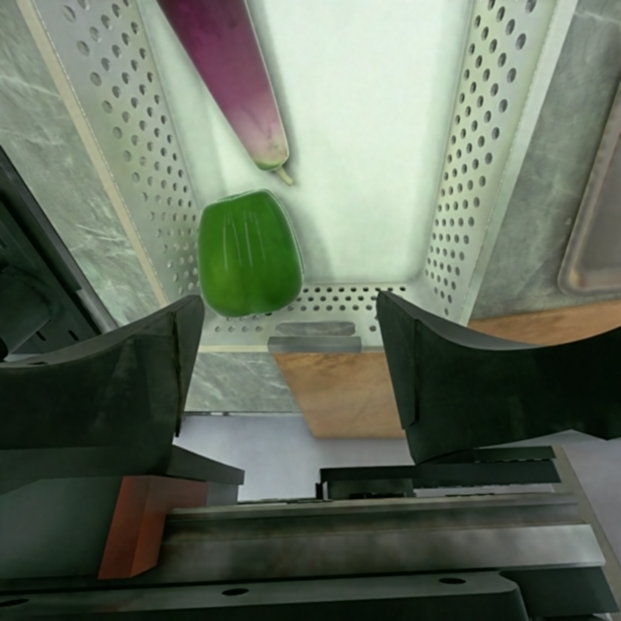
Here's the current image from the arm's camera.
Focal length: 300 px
Operator: what is distance of the green bell pepper at 251,240 to the camera
Give it in inches. Format: JSON
Robot: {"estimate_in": 7.7}
Operator: Is the purple eggplant at 218,59 at less than 10 inches from the camera? Format: JSON
Robot: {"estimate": true}
Operator: Could you tell me how far apart the purple eggplant at 218,59 and the spot at pixel 56,202 really are, in inches? Format: JSON
Robot: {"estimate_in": 7.7}
Operator: Give the depth of the spot at pixel 56,202 relative to the camera. Give it in inches. Format: JSON
Robot: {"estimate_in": 10.1}
Operator: Please determine how far apart the spot at pixel 164,393 and the spot at pixel 364,408 are. Give it in inches. Format: JSON
Robot: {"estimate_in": 12.8}
Operator: How far away does the spot at pixel 164,393 sit from the point where this was shot, in inches? Format: JSON
Robot: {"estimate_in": 4.6}
